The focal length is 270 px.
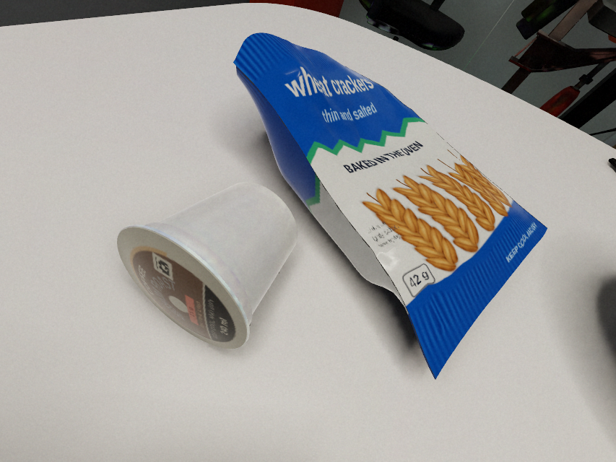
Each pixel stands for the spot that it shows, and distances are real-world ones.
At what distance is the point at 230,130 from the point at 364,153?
0.084 m

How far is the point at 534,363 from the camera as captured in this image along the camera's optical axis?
0.451ft

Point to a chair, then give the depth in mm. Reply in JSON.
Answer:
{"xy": [432, 37], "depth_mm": 1388}

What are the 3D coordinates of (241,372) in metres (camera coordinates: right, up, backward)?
(-0.025, -0.052, -0.100)

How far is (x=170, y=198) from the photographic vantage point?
0.430ft

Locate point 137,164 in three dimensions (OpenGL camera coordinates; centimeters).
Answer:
(-8.7, 3.4, -13.6)

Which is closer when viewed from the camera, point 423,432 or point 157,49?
point 423,432

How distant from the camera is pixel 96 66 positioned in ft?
0.548

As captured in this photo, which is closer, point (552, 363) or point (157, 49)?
point (552, 363)

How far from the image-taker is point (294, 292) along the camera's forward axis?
12.3 centimetres

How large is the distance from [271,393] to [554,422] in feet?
0.422

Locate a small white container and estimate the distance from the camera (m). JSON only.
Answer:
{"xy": [236, 245], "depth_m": 0.078}

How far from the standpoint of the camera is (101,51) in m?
0.176

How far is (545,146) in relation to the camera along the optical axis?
0.285 m

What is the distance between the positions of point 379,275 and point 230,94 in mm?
161

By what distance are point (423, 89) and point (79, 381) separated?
336 millimetres

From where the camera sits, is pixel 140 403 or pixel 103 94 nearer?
pixel 140 403

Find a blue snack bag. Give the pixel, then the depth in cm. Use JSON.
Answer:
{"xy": [443, 226], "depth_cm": 12.4}

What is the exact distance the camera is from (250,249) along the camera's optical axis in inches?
3.21

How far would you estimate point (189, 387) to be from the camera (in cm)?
9.3
